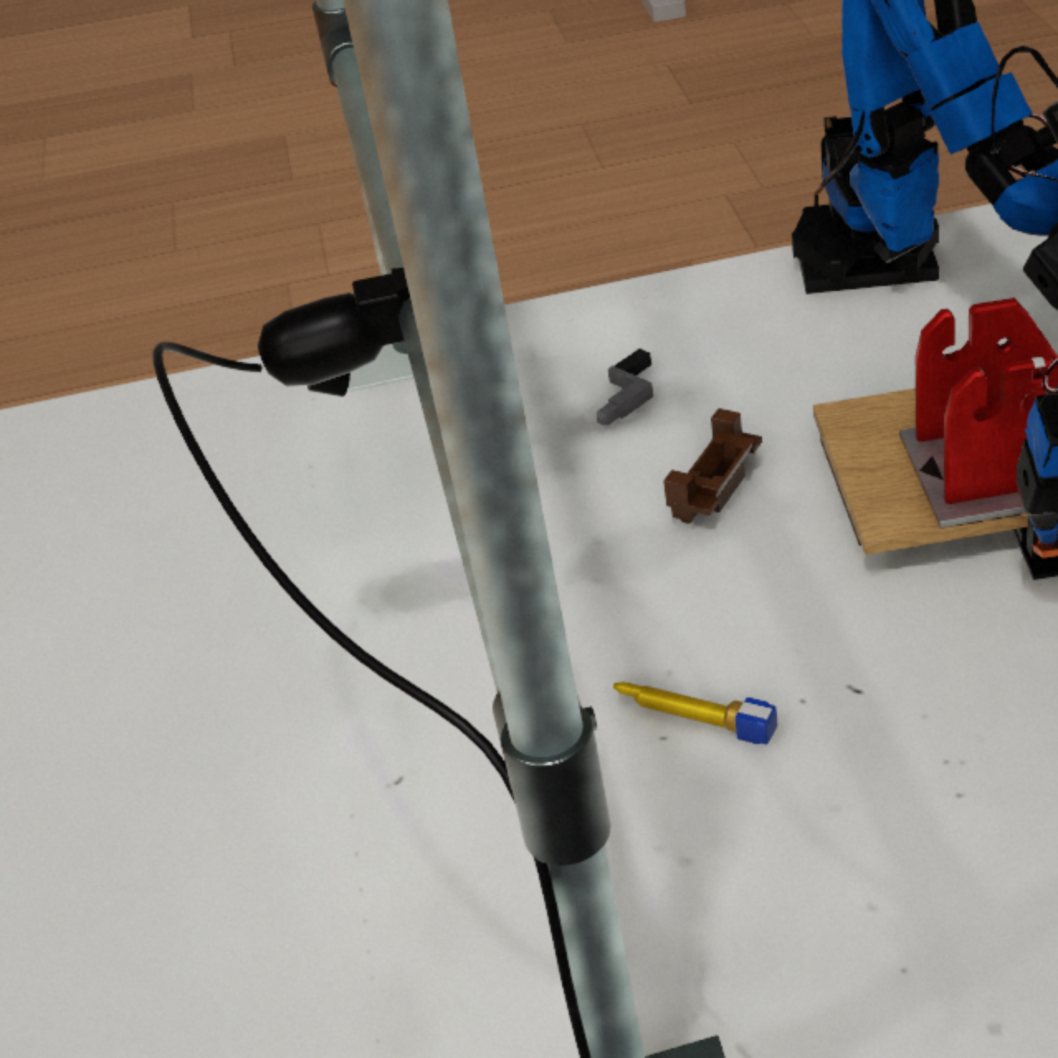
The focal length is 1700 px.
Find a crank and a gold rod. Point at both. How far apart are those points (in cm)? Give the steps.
Crank: at (622, 371), depth ~ 117.7 cm
Gold rod: at (744, 721), depth ~ 90.5 cm
Difference across the image ~ 23.0 cm
Depth difference = 117.7 - 90.5 = 27.2 cm
Straight-line distance = sqrt(difference across the image**2 + depth difference**2) = sqrt(23.0**2 + 27.2**2) = 35.6 cm
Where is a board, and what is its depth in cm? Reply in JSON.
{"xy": [873, 468], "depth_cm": 104.4}
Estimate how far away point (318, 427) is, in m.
1.169
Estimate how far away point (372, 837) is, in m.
0.880
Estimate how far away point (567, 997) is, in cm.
62.8
